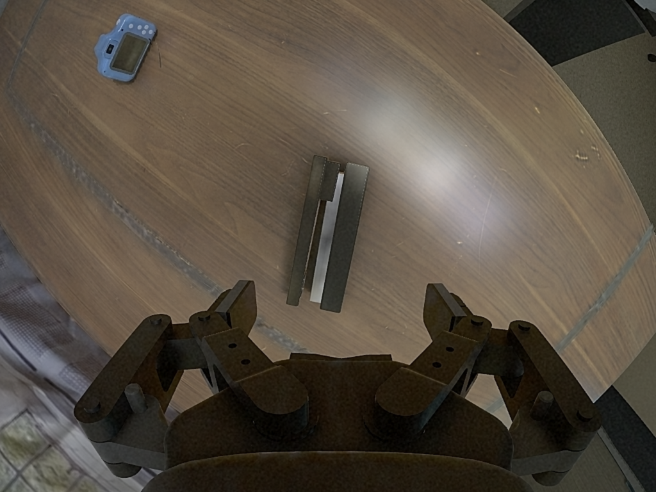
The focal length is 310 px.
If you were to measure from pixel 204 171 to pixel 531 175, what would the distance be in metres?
0.367

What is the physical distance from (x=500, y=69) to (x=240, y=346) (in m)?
0.350

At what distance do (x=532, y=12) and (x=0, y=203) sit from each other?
1.131m

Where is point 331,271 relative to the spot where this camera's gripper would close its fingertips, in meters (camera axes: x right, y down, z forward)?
(-0.003, 0.000, 0.148)

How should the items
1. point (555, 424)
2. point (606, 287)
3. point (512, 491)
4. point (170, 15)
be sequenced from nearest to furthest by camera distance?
1. point (512, 491)
2. point (555, 424)
3. point (170, 15)
4. point (606, 287)

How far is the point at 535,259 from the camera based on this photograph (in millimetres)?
310

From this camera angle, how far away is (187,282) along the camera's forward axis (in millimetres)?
360

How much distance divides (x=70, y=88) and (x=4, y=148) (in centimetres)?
25.3

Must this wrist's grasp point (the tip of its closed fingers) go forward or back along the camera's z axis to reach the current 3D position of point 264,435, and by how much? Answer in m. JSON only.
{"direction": "back", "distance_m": 0.099}

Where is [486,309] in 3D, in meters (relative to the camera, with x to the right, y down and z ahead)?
(0.192, 0.077, 0.333)

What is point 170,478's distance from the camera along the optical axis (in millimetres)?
27

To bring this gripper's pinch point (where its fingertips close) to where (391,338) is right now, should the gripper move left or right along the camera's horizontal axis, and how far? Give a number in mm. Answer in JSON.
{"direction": "right", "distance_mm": 71}

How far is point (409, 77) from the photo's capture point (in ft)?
0.891

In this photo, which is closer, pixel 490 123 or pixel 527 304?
pixel 490 123

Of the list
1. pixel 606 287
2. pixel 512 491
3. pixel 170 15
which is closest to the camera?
pixel 512 491

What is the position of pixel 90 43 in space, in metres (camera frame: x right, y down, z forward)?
(-0.343, -0.292, 0.278)

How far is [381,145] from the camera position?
11.60 inches

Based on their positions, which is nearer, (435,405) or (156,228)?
(435,405)

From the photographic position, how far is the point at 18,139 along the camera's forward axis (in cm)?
32.7

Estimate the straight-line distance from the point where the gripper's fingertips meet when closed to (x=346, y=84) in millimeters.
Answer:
226

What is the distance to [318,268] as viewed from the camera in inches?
12.08

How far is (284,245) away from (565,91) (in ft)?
1.246

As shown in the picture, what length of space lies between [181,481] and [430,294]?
13.1 centimetres

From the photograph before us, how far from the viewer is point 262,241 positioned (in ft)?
1.099

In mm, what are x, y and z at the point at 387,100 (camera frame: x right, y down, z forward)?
(60, -146, 281)

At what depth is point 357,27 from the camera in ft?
0.855

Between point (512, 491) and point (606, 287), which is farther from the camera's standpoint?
point (606, 287)
